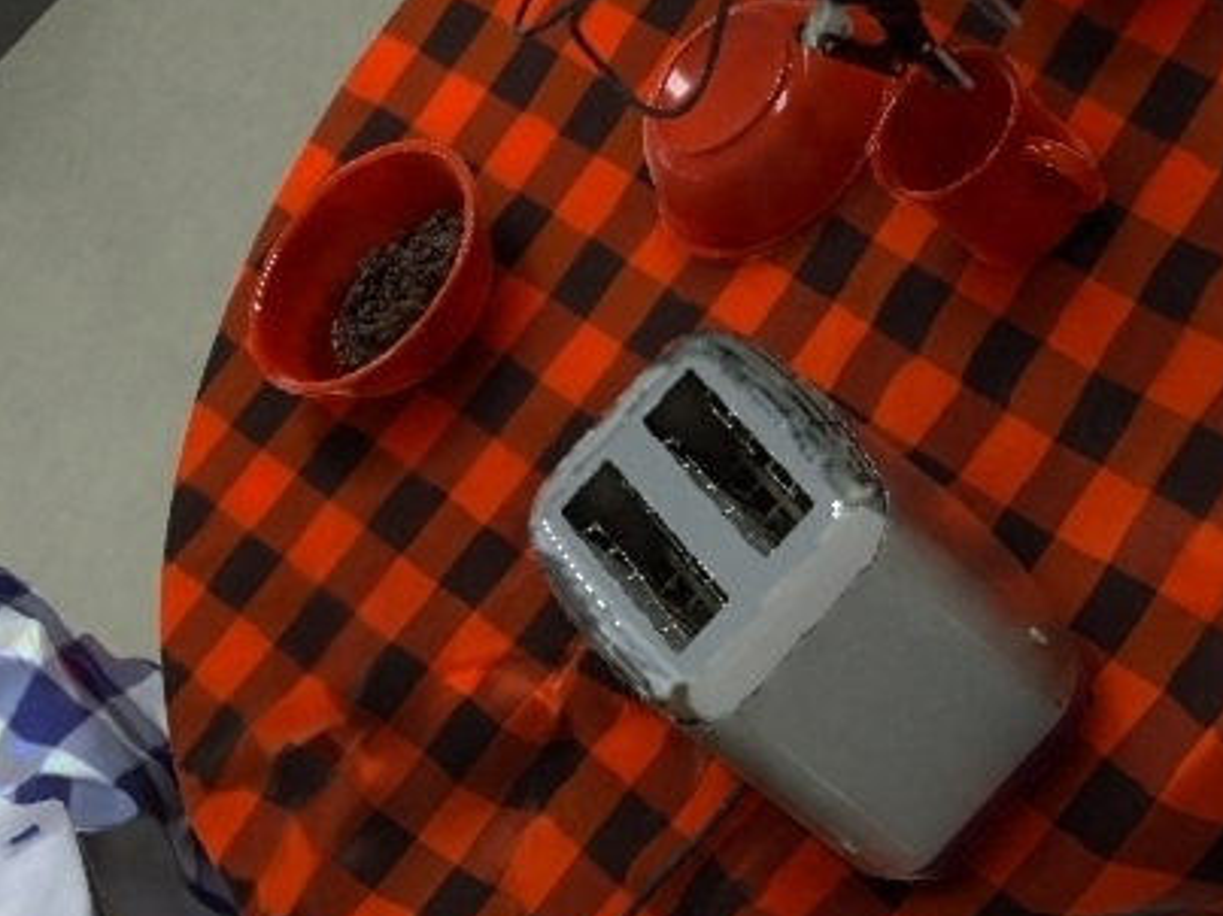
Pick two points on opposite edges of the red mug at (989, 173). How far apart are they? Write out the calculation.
Actual size ≈ 11.5 cm
Edges: (907, 78), (1053, 247)
Apparent size = √((1053 − 907)² + (247 − 78)²) = 223 px
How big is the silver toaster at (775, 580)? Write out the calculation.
Actual size ≈ 27.1 cm
Edges: (589, 431), (1031, 785)
Apparent size = √((1031 − 589)² + (785 − 431)²) = 566 px
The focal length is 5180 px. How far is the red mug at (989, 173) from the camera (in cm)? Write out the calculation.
Distance from the camera = focal length × actual size ÷ apparent size = 5180 × 11.5 ÷ 223 = 267.1 cm
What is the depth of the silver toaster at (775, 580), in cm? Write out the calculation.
Distance from the camera = focal length × actual size ÷ apparent size = 5180 × 27.1 ÷ 566 = 248.0 cm
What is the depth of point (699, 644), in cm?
236.7
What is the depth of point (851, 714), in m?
2.388
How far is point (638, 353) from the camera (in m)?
2.806
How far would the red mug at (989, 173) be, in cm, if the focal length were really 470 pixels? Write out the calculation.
Distance from the camera = focal length × actual size ÷ apparent size = 470 × 11.5 ÷ 223 = 24.2 cm
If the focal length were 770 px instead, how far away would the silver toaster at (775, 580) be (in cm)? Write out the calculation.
Distance from the camera = focal length × actual size ÷ apparent size = 770 × 27.1 ÷ 566 = 36.9 cm
